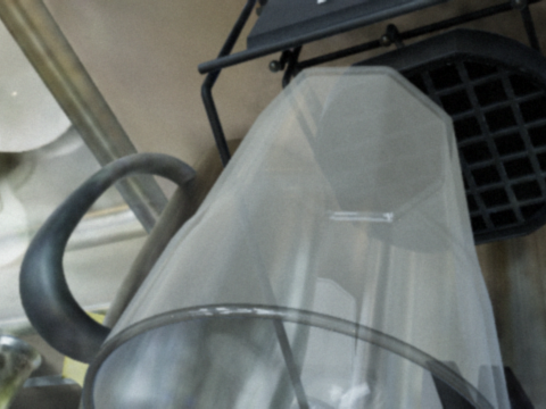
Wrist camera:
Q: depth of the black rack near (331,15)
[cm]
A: It's 28.1cm away.
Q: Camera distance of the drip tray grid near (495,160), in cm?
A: The camera is 29.8cm from the drip tray grid near (495,160).
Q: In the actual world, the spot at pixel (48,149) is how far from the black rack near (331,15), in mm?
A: ~474mm
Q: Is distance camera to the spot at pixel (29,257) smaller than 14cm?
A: no
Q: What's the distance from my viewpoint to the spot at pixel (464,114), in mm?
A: I'd estimate 285mm.
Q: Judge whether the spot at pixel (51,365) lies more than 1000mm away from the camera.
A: no
